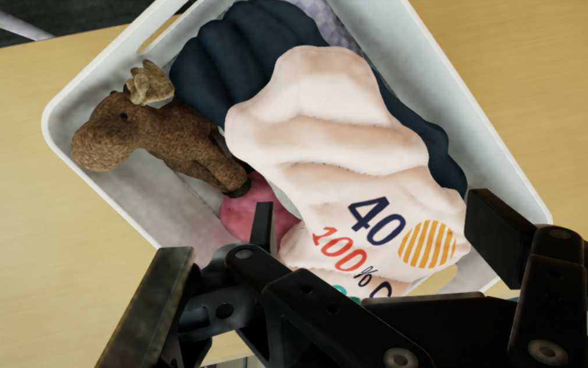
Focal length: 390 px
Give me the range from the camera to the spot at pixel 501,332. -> 8.2 centimetres
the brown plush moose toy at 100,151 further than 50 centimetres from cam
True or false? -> False
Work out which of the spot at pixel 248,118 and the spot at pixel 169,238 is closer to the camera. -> The spot at pixel 248,118
